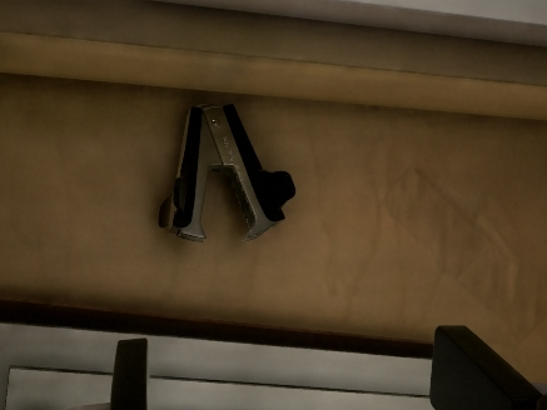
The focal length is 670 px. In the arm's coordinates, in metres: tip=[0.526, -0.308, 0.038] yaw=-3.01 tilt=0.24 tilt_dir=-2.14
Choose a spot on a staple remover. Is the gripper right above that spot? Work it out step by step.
Staple remover: at (208, 135)
Spot straight below the gripper: (190, 280)
Offset right in the picture ≈ 0.007 m
Offset up in the picture ≈ 0.060 m
Picture right, in the arm's axes = (cos(yaw), sin(yaw)) = (cos(-3.01), sin(-3.01)) = (-0.991, -0.131)
Picture up, in the arm's axes = (-sin(yaw), cos(yaw)) = (0.131, -0.991)
Move = offset right × picture right + offset up × picture up = 0.007 × (-0.991, -0.131) + 0.060 × (0.131, -0.991) = (0.001, -0.060) m
Goal = tip + move = (0.526, -0.308) + (0.001, -0.060) = (0.527, -0.368) m
Length of the move = √(0.001² + (-0.060)²) = 0.060 m
Lined up (within 0.02 m)? 0.060 ≥ 0.02, so no
